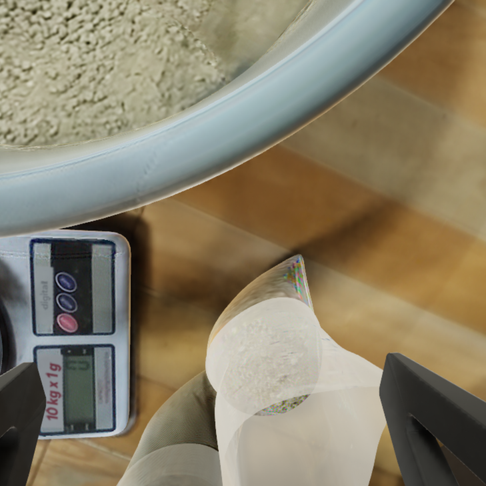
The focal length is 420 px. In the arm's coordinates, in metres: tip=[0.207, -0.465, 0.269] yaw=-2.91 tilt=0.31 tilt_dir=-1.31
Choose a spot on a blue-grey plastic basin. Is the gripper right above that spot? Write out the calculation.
Blue-grey plastic basin: at (161, 157)
Where the gripper would land: (217, 249)
Error right in the picture ~ -0.014 m
Error up in the picture ~ 0.056 m
Picture right, in the arm's axes = (cos(yaw), sin(yaw)) = (cos(-2.91), sin(-2.91)) = (-0.973, -0.230)
Picture up, in the arm's axes = (-sin(yaw), cos(yaw)) = (0.230, -0.973)
Move = error right * picture right + error up * picture up = -0.014 * (-0.973, -0.230) + 0.056 * (0.230, -0.973) = (0.027, -0.051) m
New position = tip + move = (0.207, -0.465) + (0.027, -0.051) = (0.234, -0.516) m
Distance to move = sqrt(0.027**2 + (-0.051)**2) = 0.058 m
Lined up (within 0.02 m)? 0.058 >= 0.02, so no
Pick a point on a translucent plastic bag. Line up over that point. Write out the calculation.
Translucent plastic bag: at (333, 462)
Where the gripper would land: (217, 249)
Error right in the picture ~ 0.050 m
Error up in the picture ~ -0.075 m
Picture right, in the arm's axes = (cos(yaw), sin(yaw)) = (cos(-2.91), sin(-2.91)) = (-0.973, -0.230)
Picture up, in the arm's axes = (-sin(yaw), cos(yaw)) = (0.230, -0.973)
Move = error right * picture right + error up * picture up = 0.050 * (-0.973, -0.230) + (-0.075) * (0.230, -0.973) = (-0.066, 0.061) m
New position = tip + move = (0.207, -0.465) + (-0.066, 0.061) = (0.141, -0.404) m
Distance to move = sqrt((-0.066)**2 + 0.061**2) = 0.090 m
Lined up already (within 0.02 m)? 0.090 >= 0.02, so no
